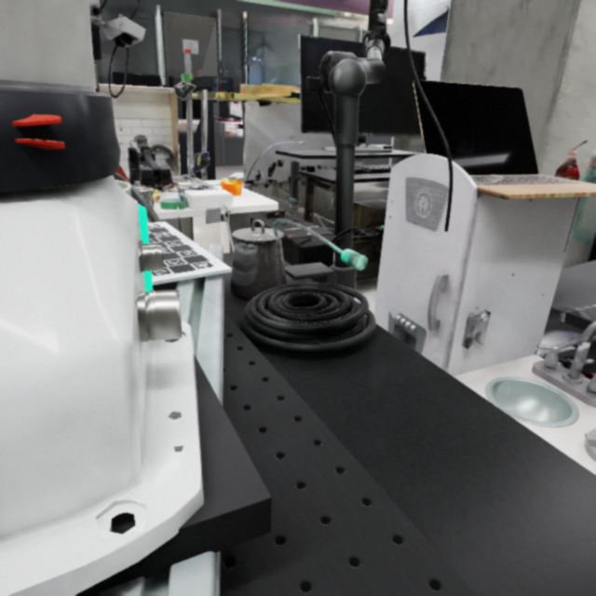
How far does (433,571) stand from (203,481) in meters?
0.114

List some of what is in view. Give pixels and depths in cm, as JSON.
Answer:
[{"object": "toy tap spout", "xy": [575, 369], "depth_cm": 92.8}, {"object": "small pot lid", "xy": [264, 234], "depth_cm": 49.2}]

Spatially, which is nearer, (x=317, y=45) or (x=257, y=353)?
(x=257, y=353)

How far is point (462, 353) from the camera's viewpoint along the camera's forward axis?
0.962 m

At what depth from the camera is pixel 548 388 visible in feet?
3.091

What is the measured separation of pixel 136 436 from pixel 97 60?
796 millimetres

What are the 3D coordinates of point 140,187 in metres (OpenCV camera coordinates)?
(-0.501, -0.350, 1.467)

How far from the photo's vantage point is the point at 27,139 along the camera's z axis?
0.519ft

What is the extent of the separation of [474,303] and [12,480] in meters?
0.898

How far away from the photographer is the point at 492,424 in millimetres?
326

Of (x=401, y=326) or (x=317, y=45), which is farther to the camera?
(x=317, y=45)

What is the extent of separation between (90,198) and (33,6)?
70mm

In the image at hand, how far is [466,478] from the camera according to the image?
0.913 feet

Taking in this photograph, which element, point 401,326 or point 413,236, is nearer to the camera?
point 413,236

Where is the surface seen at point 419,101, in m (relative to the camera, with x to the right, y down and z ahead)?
(0.253, -0.410, 0.961)

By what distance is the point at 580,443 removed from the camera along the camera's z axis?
2.578 feet

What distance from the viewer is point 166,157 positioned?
234.1 cm

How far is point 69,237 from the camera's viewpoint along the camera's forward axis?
0.169m
